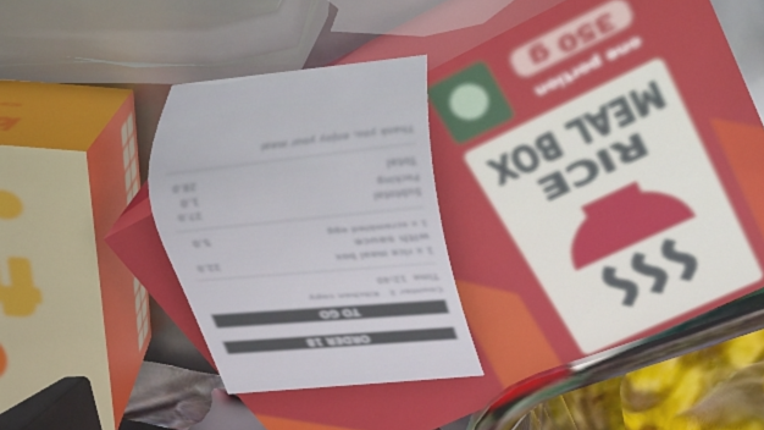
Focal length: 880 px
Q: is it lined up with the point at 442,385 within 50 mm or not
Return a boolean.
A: False
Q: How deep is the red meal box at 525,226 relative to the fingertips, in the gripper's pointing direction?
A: Roughly 127 mm.
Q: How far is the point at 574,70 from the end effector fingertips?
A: Roughly 131 mm.
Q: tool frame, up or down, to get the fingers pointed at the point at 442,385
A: Down.
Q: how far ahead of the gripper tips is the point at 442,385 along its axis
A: Roughly 127 mm.
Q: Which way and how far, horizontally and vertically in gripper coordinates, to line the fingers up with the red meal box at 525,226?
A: 24 mm right / 49 mm down.
